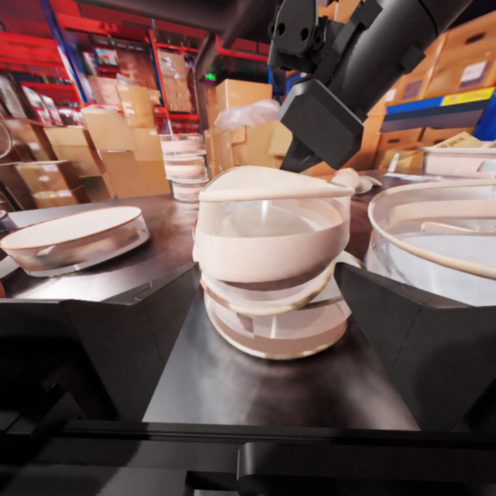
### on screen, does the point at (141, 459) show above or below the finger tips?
below

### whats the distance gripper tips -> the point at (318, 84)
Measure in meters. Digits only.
0.120

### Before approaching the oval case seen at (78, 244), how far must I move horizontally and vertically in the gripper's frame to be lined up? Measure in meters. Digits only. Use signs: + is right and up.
[-0.240, -0.026]

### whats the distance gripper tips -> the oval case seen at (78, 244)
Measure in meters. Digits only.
0.264

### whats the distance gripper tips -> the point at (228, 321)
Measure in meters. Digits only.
0.068

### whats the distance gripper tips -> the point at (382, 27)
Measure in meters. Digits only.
0.186

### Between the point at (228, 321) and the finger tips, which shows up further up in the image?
the finger tips

